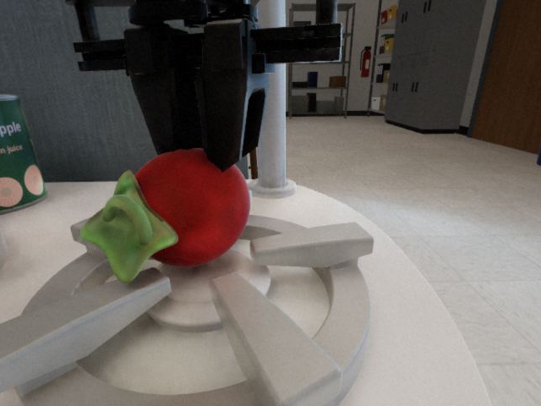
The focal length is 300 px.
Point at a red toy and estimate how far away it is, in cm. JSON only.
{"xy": [177, 194], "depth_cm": 10.1}
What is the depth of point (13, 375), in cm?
7.4
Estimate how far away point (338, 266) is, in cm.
13.1
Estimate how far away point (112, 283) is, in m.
0.101
